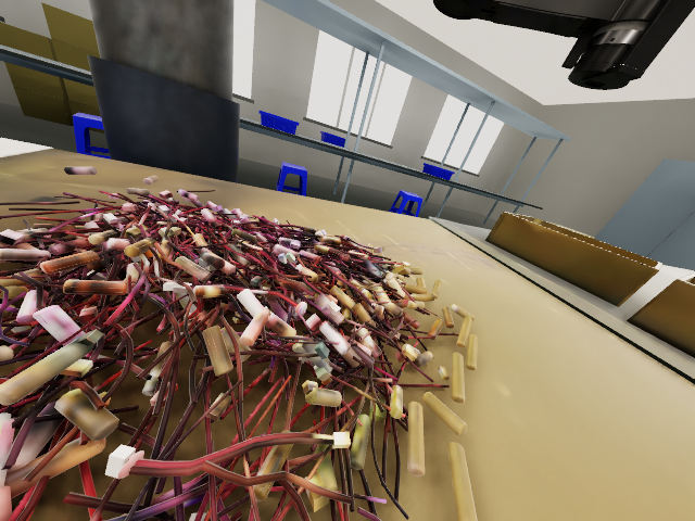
Report the depth value at the brown box near (613, 274). Roughly 9.6 in
What's the depth to the point at (649, 335)? Roughly 7.7 in
what is distance of the point at (193, 160) to the camera Roughly 11.3 in
